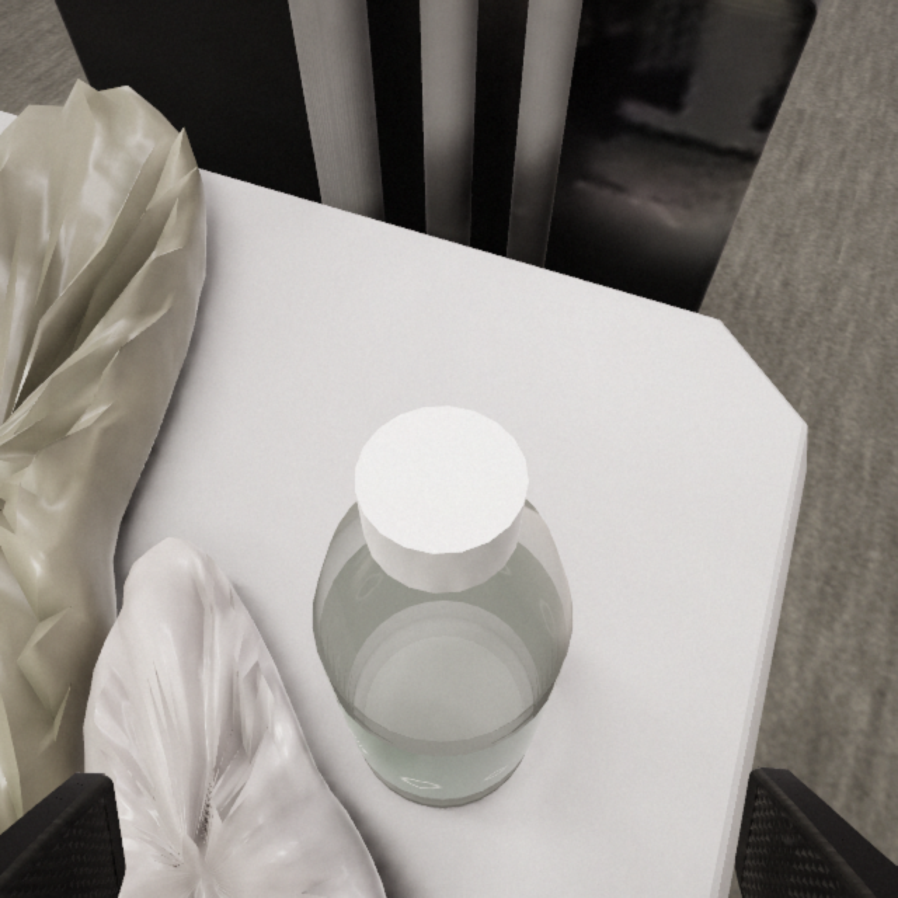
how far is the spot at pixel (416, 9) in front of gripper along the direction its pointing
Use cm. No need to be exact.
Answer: 37 cm.
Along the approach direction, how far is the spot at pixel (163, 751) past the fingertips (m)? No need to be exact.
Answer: 0.07 m.
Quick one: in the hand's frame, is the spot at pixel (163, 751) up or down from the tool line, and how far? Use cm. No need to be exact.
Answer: 5 cm down.
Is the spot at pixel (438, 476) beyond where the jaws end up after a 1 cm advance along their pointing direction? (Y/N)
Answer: Y.
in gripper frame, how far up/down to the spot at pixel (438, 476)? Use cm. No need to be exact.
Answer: 5 cm up.
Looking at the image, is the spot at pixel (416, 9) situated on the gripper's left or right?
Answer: Left.
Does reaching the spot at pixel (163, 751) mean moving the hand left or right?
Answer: Left.
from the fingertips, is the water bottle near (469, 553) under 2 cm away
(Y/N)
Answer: N.
